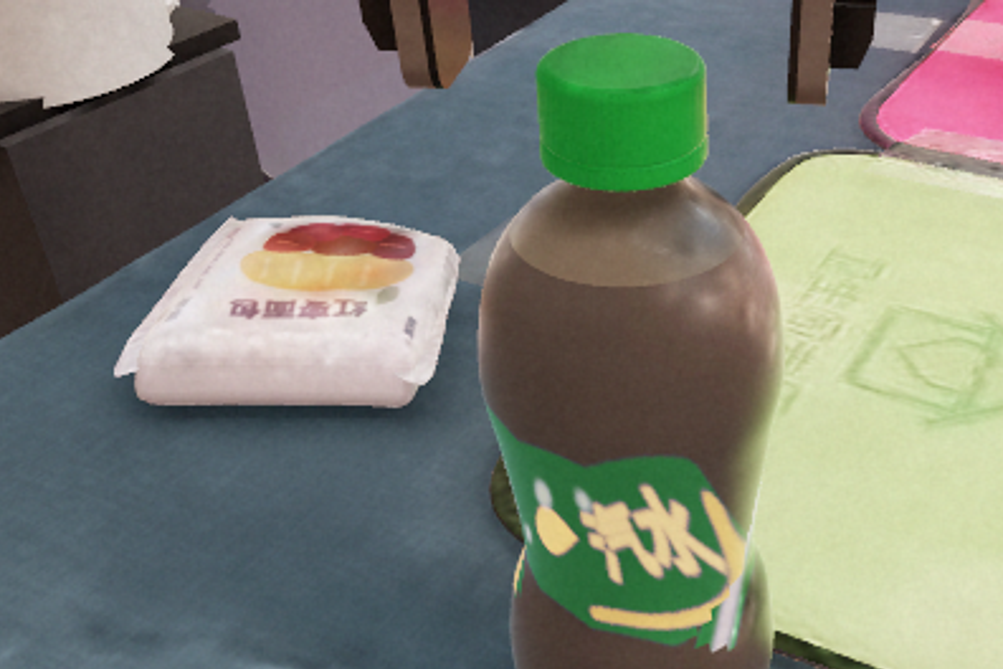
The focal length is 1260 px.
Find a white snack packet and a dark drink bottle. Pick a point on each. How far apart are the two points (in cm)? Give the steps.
White snack packet: pixel (274, 285), depth ≈ 42.2 cm
Dark drink bottle: pixel (657, 530), depth ≈ 25.2 cm
Offset in the image plane ≈ 15.4 cm
Depth offset = 42.2 − 25.2 = 17.0 cm
Straight-line distance = √(offset in the image plane² + depth offset²) = √(15.4² + 17.0²) = 22.9 cm
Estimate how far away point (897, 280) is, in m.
0.471
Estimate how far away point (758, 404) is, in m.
0.244
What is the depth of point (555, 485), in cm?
24.7
